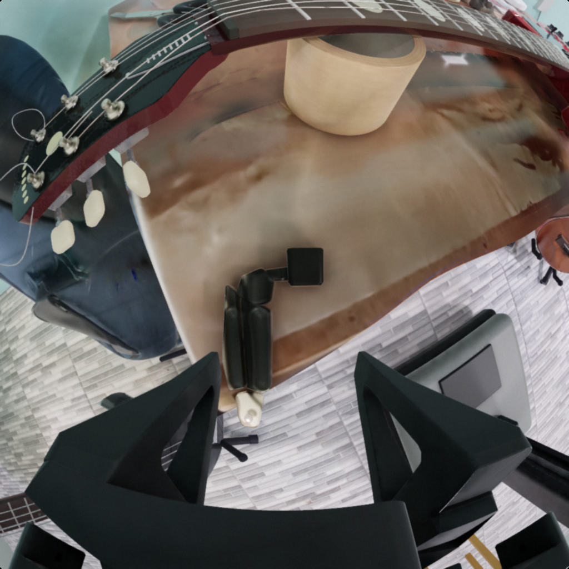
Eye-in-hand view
Viewed through the wrist-mounted camera, the point at (283, 30) is displaced vertically from the gripper's boresight by 0.15 meters up.
The fingertips would draw even with the point at (363, 60) after a forward move of 0.07 meters.
You point straight at the point at (60, 250) after moving 0.13 meters to the left and 0.04 meters up.
Relative to the gripper, the point at (363, 60) is on the right.
Moving straight along its axis, the tool tip reaches the level of the point at (283, 30) after 0.05 meters.
